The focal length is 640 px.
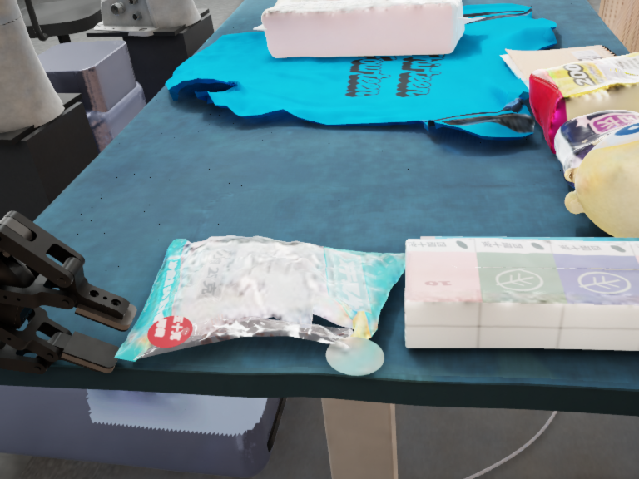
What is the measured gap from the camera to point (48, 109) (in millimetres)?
931

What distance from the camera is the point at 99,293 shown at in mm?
449

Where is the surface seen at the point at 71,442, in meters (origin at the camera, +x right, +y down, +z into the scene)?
(-0.478, 0.393, 1.239)

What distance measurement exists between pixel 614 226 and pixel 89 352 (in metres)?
0.436

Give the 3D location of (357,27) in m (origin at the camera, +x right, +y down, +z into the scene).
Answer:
(0.059, -0.332, 1.006)

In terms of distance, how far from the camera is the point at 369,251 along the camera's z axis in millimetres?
583

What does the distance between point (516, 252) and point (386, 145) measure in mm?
309

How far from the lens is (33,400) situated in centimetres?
118.4

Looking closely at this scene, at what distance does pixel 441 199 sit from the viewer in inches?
25.45

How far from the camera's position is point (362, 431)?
2.492ft

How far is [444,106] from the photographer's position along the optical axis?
0.838 m

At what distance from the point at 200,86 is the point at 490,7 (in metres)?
0.560

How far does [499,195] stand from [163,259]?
13.22 inches

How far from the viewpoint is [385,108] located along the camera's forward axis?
85.0 cm

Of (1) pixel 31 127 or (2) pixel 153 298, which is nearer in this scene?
(2) pixel 153 298

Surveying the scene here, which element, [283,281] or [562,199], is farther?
[562,199]

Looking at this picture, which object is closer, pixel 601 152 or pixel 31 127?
pixel 601 152
